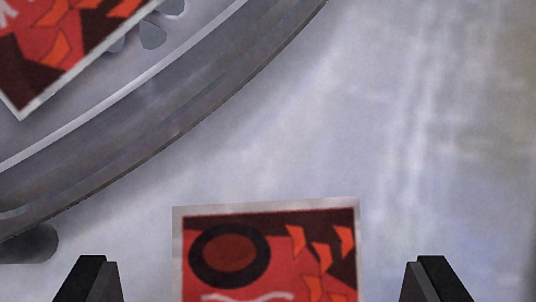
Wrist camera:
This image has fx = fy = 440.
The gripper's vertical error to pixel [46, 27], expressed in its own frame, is 66 mm up.
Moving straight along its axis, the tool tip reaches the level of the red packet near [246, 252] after 21 mm.
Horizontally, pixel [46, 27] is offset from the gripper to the left.
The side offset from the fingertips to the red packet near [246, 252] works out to 4 mm to the left.
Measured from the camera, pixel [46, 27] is 112 mm away.
